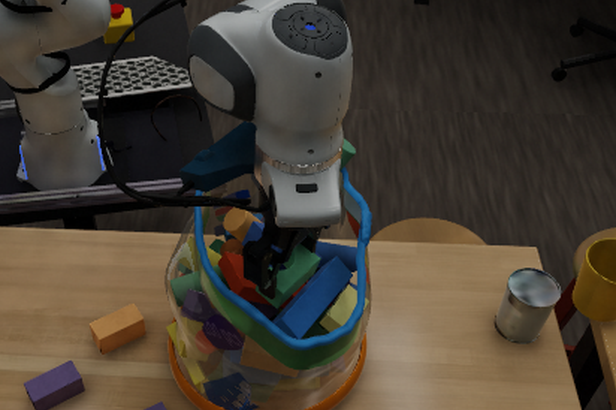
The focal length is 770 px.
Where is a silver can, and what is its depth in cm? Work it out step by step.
Pixel: (519, 325)
Edge pixels: (508, 339), (542, 271)
Size in pixels = √((542 − 508)² + (339 − 271)²) = 76 px
True size ≈ 11.4 cm
Distance from the camera = focal length × true size ÷ size in pixels = 770 × 11.4 ÷ 76 = 115.5 cm
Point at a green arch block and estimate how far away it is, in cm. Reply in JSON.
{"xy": [295, 276], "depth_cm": 91.5}
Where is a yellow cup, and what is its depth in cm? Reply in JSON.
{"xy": [609, 286], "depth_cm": 110.3}
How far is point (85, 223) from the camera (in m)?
1.64
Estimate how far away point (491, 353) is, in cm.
114.2
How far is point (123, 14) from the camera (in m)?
1.79
